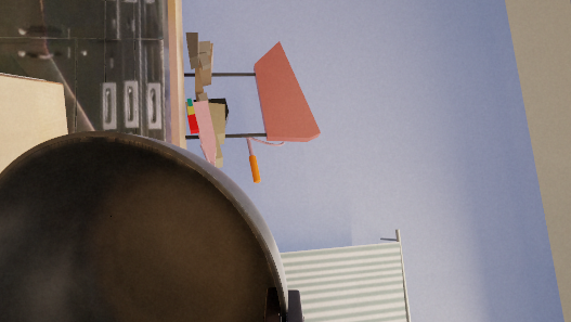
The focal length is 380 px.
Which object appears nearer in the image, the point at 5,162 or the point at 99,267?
the point at 99,267

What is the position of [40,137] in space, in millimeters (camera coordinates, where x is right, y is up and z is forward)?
(-244, 24, 373)

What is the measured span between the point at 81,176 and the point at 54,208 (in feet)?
0.09

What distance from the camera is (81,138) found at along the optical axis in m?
0.17

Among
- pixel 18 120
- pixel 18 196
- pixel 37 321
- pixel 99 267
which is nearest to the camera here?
pixel 18 196

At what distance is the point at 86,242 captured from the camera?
0.24m

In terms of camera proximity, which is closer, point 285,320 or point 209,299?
point 285,320

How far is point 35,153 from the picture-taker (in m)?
0.17

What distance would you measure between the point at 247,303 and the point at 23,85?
0.29 m

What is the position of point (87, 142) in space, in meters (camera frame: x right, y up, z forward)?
(-0.097, 0.009, 0.183)

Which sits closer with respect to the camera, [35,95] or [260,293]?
[260,293]

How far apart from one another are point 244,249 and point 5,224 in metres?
0.13

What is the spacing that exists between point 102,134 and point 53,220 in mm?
95

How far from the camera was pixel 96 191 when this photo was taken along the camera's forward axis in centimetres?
23.0

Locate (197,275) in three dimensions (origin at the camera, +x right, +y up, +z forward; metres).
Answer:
(-0.055, -0.072, 0.237)

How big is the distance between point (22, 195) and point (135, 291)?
0.09 meters

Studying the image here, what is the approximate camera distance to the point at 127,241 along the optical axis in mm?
243

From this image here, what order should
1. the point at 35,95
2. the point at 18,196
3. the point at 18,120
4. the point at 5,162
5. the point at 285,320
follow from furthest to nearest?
1. the point at 35,95
2. the point at 18,120
3. the point at 5,162
4. the point at 18,196
5. the point at 285,320

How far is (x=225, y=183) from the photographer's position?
16.4 centimetres

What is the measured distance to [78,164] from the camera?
206 mm

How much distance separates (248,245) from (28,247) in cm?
12.7

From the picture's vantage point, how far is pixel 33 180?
197mm

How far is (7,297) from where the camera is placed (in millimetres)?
211
